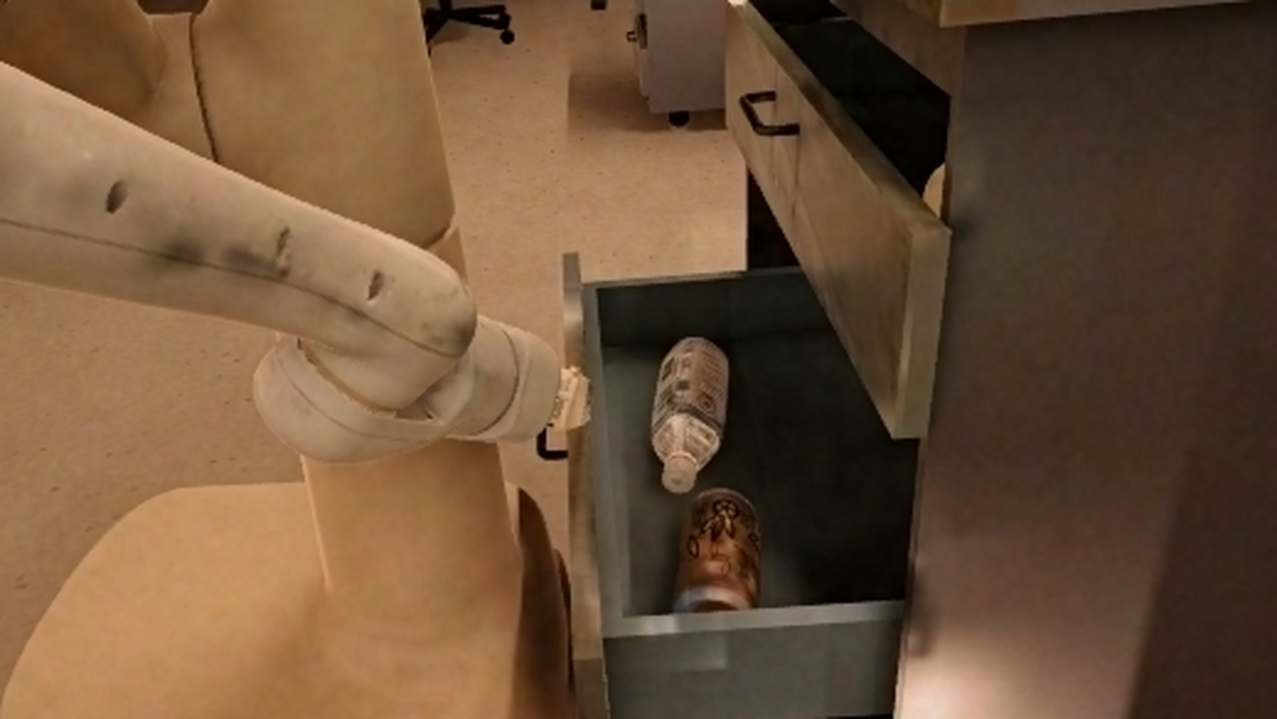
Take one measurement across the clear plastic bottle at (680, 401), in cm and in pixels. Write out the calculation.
Real size ≈ 7.2 cm
Endpoints: (654, 397), (725, 409)
Apparent size = √((725 - 654)² + (409 - 397)²) = 72 px
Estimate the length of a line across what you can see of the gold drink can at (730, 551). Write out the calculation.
Real size ≈ 6.2 cm
Endpoints: (679, 550), (760, 553)
Apparent size = √((760 - 679)² + (553 - 550)²) = 81 px
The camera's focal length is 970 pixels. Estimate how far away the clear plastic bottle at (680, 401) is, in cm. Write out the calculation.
Depth = focal length · real size / apparent size = 970 · 7.2 / 72 = 97.0 cm
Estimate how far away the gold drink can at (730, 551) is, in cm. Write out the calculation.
Depth = focal length · real size / apparent size = 970 · 6.2 / 81 = 74.2 cm
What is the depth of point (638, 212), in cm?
240.8
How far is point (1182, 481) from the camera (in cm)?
55.4
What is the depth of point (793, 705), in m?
0.68
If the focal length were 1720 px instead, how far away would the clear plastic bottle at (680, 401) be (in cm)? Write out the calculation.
Depth = focal length · real size / apparent size = 1720 · 7.2 / 72 = 172.0 cm
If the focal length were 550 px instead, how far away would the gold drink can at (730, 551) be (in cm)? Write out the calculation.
Depth = focal length · real size / apparent size = 550 · 6.2 / 81 = 42.1 cm
